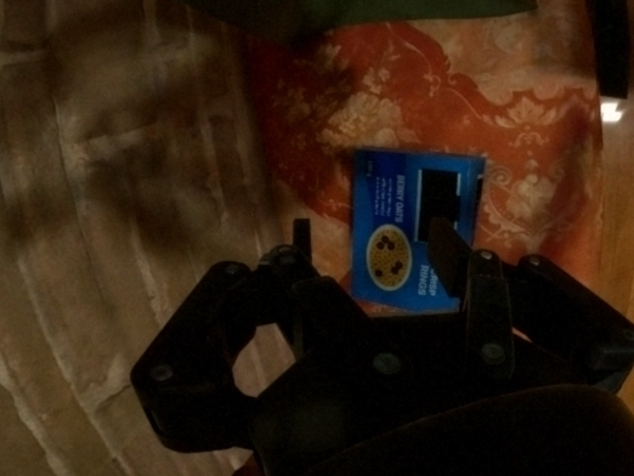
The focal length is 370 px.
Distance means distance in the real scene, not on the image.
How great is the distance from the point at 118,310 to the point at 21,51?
25.2cm

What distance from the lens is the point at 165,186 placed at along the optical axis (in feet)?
1.198

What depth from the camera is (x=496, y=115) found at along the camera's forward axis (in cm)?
35.3

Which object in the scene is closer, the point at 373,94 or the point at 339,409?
the point at 339,409

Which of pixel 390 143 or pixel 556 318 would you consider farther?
pixel 390 143

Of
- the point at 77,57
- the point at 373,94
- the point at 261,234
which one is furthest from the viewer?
the point at 261,234

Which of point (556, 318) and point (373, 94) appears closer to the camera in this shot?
point (556, 318)

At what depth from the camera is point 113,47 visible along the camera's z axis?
29.0 centimetres

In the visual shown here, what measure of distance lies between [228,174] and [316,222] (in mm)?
134

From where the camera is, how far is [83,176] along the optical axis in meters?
0.280

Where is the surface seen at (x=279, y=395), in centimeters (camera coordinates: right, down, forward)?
(-0.8, 3.4, 7.4)

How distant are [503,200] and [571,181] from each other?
0.279 feet

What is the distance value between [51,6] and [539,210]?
54.3cm

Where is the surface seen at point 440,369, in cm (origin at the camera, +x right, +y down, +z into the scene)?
(2.9, 3.1, 7.9)

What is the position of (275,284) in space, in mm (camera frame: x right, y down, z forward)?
(-14, 15, 119)

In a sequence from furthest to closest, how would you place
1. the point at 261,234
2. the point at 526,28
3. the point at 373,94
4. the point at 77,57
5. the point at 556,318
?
the point at 261,234
the point at 373,94
the point at 526,28
the point at 77,57
the point at 556,318

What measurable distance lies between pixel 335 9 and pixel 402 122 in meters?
0.153

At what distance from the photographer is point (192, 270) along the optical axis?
15.70 inches

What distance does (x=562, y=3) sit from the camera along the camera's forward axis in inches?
10.70

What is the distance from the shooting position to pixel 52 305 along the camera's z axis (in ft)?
0.831

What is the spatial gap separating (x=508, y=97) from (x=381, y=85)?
14.5 cm

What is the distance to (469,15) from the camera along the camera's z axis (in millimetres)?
320

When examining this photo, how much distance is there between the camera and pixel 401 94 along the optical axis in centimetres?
39.1
